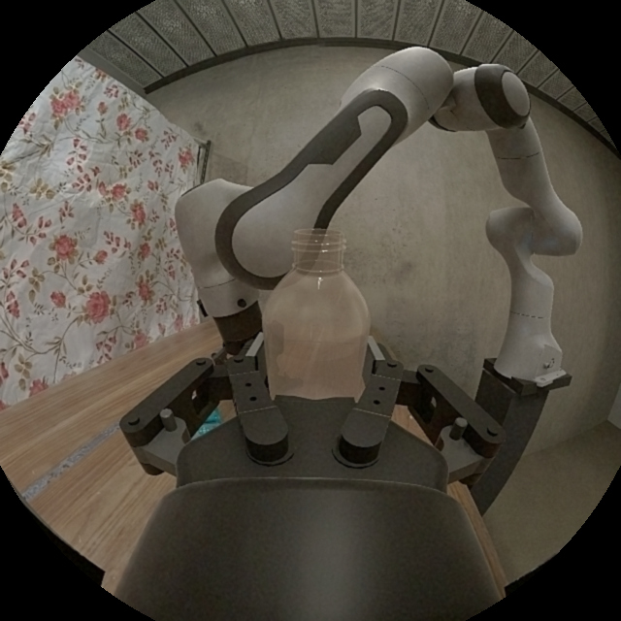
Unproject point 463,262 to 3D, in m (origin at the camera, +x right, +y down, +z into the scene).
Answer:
(0.647, -0.204, 0.856)

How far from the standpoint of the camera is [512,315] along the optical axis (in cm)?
40.0

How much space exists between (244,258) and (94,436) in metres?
0.336

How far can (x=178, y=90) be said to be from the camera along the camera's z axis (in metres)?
0.868

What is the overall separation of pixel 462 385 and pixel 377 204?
90.0cm

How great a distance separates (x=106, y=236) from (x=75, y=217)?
0.123 m

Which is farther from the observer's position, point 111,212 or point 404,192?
point 404,192

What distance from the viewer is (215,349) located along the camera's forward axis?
2.072 ft

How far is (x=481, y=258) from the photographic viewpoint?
2.756 ft

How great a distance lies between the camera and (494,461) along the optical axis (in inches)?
14.94

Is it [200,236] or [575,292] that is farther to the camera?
[575,292]

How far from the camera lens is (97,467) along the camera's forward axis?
0.521ft

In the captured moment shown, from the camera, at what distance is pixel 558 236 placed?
27.6cm

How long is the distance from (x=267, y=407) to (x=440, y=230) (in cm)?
102.1

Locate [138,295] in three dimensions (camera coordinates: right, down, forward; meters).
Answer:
(-0.537, -0.047, 0.610)

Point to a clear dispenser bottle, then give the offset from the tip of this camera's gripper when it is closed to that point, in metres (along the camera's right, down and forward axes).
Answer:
(317, 289), offset (0.000, -0.035, -0.048)

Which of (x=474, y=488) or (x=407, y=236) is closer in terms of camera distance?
(x=474, y=488)

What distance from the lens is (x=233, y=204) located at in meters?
0.187
